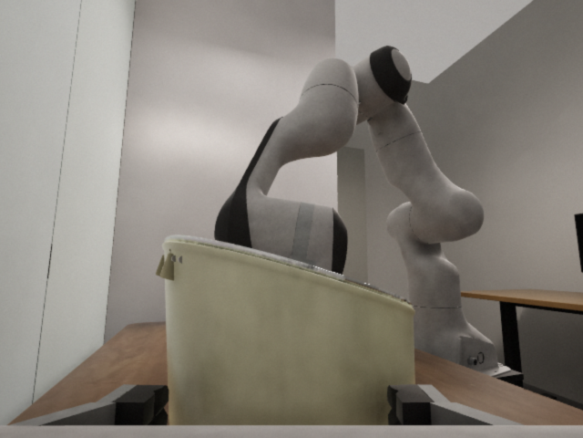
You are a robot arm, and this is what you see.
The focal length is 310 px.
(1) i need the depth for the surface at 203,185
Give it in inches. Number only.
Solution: 40.4
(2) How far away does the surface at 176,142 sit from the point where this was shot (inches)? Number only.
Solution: 40.2
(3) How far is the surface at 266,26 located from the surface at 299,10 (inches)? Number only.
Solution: 6.6
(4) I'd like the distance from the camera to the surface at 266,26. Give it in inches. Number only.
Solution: 46.1
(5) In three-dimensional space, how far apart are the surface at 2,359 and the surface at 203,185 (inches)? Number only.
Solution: 26.5
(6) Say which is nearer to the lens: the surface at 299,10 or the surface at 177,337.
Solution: surface at 177,337
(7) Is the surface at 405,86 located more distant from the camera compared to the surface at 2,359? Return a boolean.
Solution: true
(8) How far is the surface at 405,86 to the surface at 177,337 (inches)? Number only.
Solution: 24.5
